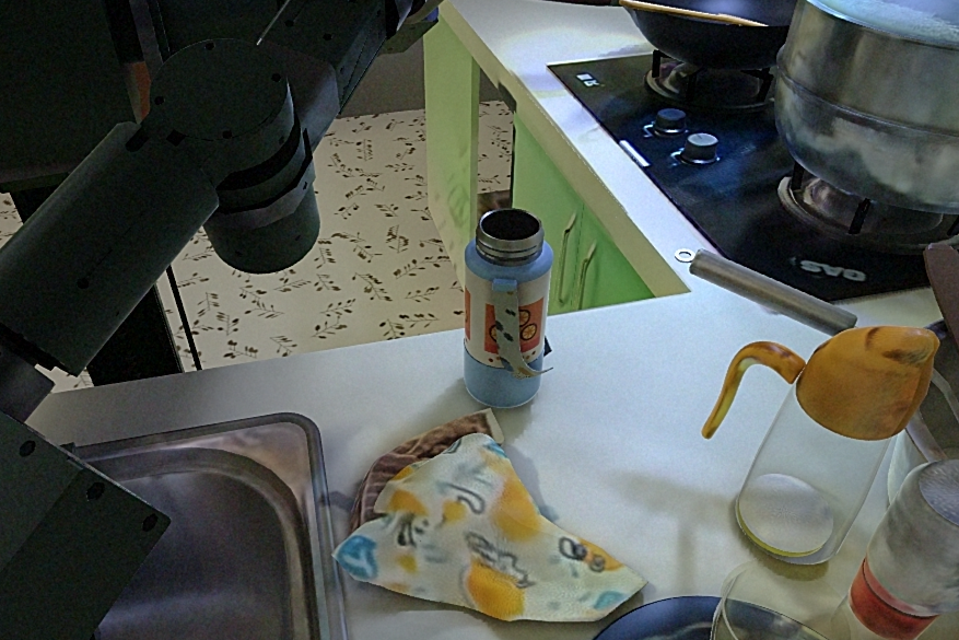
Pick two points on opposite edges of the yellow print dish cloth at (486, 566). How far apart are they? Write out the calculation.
True span ≈ 14.8 cm
Edges: (391, 479), (546, 621)
Span in the image = sqrt((546 - 391)^2 + (621 - 479)^2) = 210 px
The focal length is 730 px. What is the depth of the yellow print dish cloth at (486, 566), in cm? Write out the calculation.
Distance = focal length * true span / span in the image = 730 * 14.8 / 210 = 51.4 cm
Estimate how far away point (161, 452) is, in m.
0.621
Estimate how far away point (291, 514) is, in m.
0.580
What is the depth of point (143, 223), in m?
0.240
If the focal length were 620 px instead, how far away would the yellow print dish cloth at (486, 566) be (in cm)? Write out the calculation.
Distance = focal length * true span / span in the image = 620 * 14.8 / 210 = 43.7 cm
